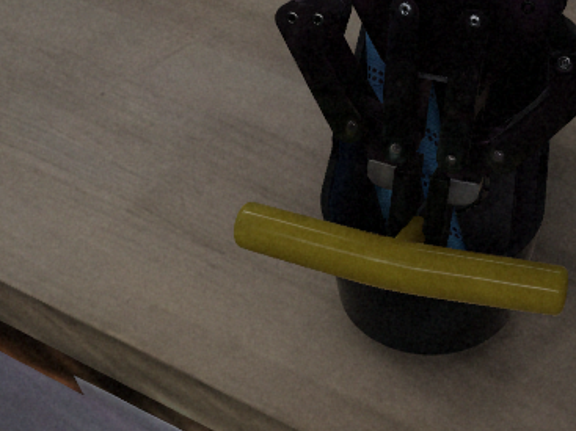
### The point at [135, 94] is further than the point at [499, 361] by how much? Use a full sentence.
Seen from the camera, the point at [135, 94] lies further off than the point at [499, 361] by about 14.4 cm.

### Quick sanity check: the yellow wrench at [532, 289] more than 100 cm out from the camera? Answer yes or no.
no

### Range to the point at [164, 119]? Use a full sentence.
The camera is separated from the point at [164, 119] by 69.0 cm.

### Could you figure out which of the point at [294, 35] and the point at [164, 182] is farther away? Use a full sentence.
Out of the point at [294, 35] and the point at [164, 182], the one further from the camera is the point at [164, 182].

### camera to the point at [113, 265] distance pls
Use a full sentence.
The camera sees the point at [113, 265] at a depth of 61.5 cm.

### How far is the point at [135, 94] away from the yellow wrench at [532, 289]? Use a full sentence.
The yellow wrench at [532, 289] lies at a distance from the point at [135, 94] of about 30.7 cm.

### How far is the point at [543, 405] from where the picture was taken? Use a full sentence.
The camera sees the point at [543, 405] at a depth of 54.4 cm.

